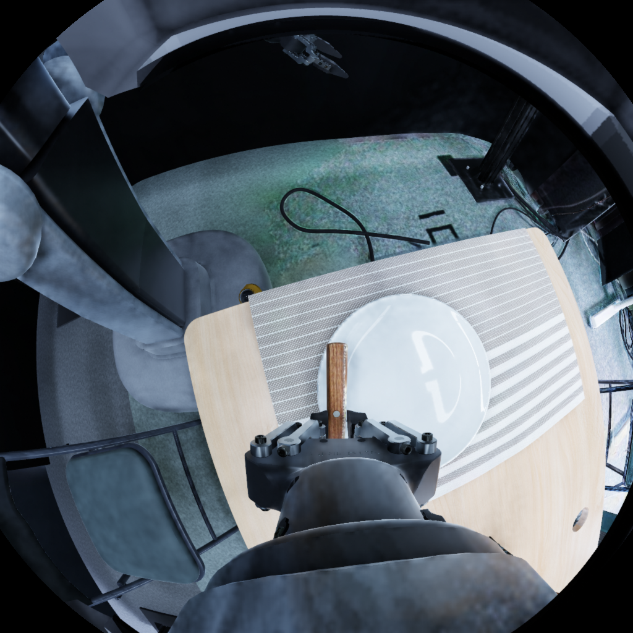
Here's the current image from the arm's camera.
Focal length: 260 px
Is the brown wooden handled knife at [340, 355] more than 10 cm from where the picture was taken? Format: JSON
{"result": true}
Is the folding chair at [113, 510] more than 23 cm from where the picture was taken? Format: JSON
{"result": true}
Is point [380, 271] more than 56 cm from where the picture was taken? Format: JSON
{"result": false}
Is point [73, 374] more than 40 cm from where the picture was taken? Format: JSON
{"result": true}
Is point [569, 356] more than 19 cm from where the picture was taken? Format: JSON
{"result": true}
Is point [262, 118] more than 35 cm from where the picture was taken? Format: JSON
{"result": true}
